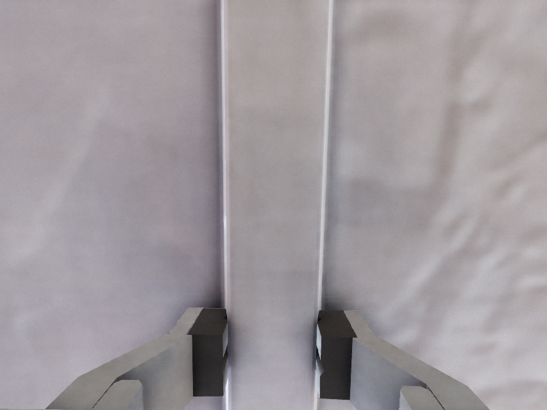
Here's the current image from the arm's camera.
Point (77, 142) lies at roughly 82 mm from the camera.
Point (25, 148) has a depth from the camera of 83 mm.
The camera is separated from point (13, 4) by 77 mm.
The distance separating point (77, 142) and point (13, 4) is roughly 45 mm.
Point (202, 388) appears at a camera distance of 68 mm.
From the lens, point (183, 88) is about 79 mm away.
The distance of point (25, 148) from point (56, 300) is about 53 mm.
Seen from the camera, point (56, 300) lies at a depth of 89 mm.
